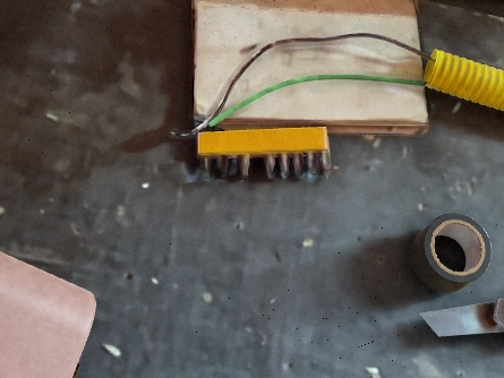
Am I right that the black tape roll is wider than 2.1 centimetres?
Yes.
